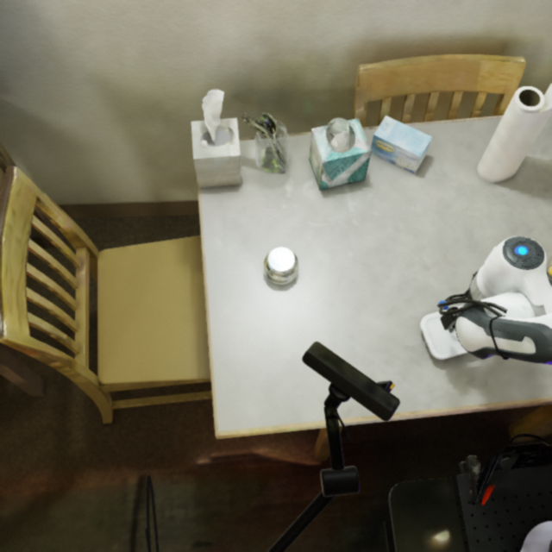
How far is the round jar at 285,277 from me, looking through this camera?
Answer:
1.53 m
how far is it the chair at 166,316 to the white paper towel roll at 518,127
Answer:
1.02 m
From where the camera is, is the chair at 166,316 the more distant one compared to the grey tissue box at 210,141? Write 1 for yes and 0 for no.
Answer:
1
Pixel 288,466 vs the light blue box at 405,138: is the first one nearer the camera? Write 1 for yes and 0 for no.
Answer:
0
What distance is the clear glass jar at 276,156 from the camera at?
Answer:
1.60 m
